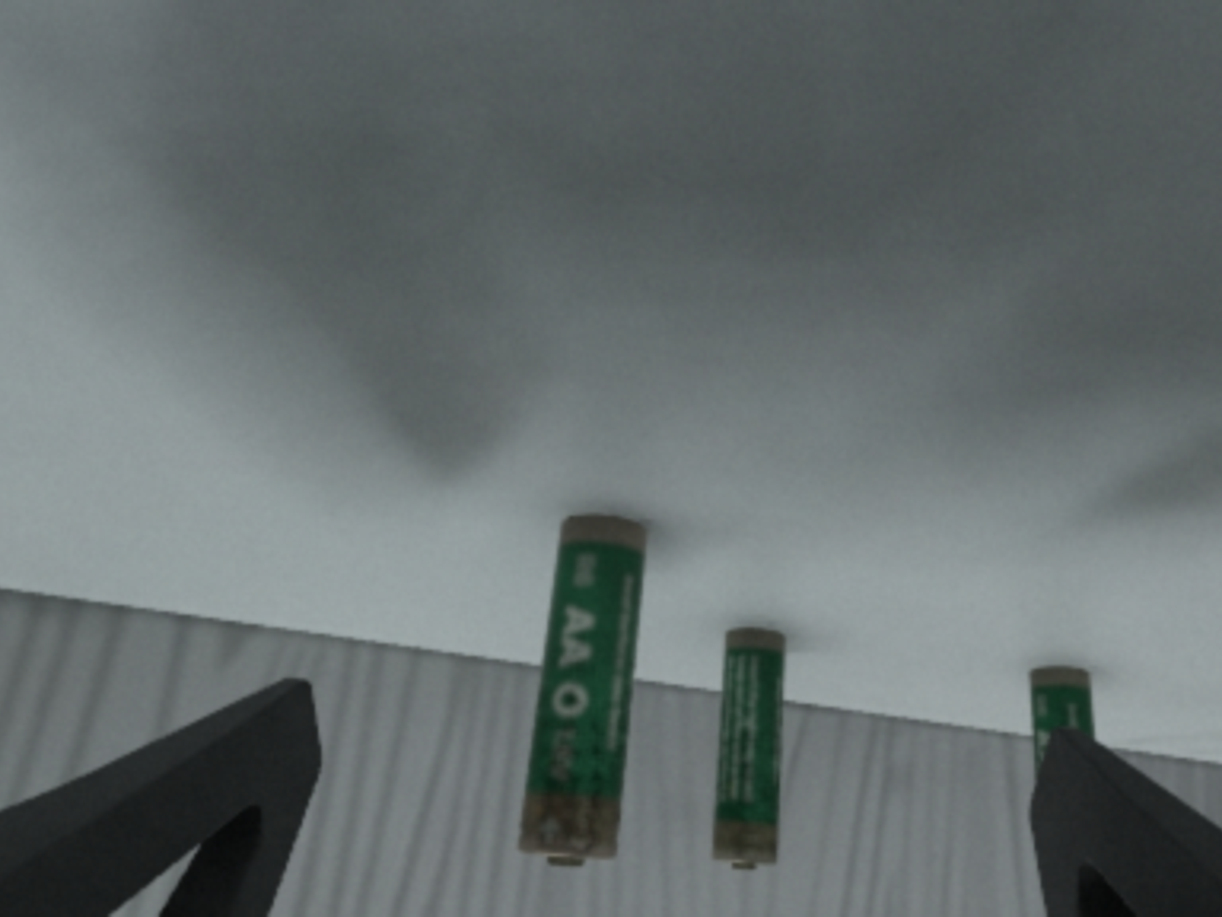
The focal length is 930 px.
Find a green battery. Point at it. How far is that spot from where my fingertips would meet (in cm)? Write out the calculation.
Where the fingertips would meet: pixel (671, 743), depth: about 11.3 cm
Green battery: pixel (577, 676), depth: about 13.3 cm
Ahead = object depth - fingertip depth = 13.3 - 11.3 = 2.0 cm
Right of the fingertips: about -1.4 cm
Down from the fingertips: about -0.3 cm
Straight-line distance = sqrt(ahead^2 + right^2 + down^2) = sqrt(2.0^2 + (-1.4)^2 + (-0.3)^2) = 2.5 cm
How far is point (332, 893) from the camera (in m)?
0.251
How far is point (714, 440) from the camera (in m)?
0.116
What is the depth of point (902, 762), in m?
0.329
